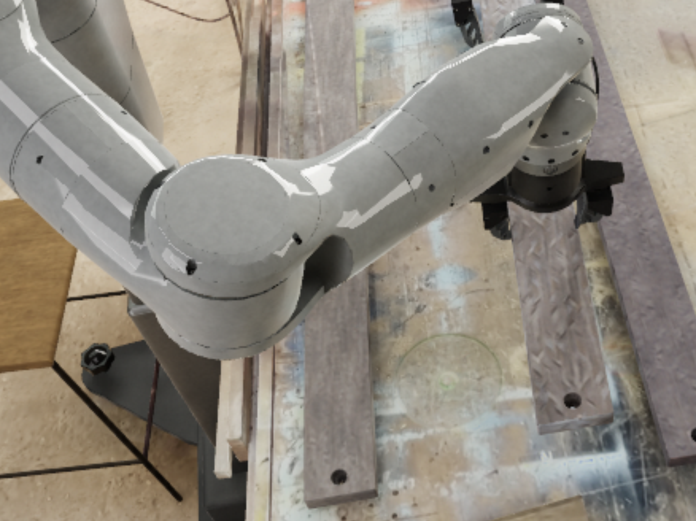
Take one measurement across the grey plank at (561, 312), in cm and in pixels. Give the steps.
True size ≈ 7.0 cm
Edge pixels: (522, 318), (594, 308)
Apparent size = sqrt((594 - 522)^2 + (318 - 308)^2) = 73 px
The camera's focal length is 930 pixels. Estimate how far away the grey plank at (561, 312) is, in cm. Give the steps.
Depth = focal length * true size / apparent size = 930 * 7.0 / 73 = 89.2 cm
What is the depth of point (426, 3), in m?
1.40
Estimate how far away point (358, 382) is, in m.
0.99
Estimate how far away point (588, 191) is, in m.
0.90
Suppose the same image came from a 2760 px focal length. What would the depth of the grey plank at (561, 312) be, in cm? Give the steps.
Depth = focal length * true size / apparent size = 2760 * 7.0 / 73 = 264.7 cm
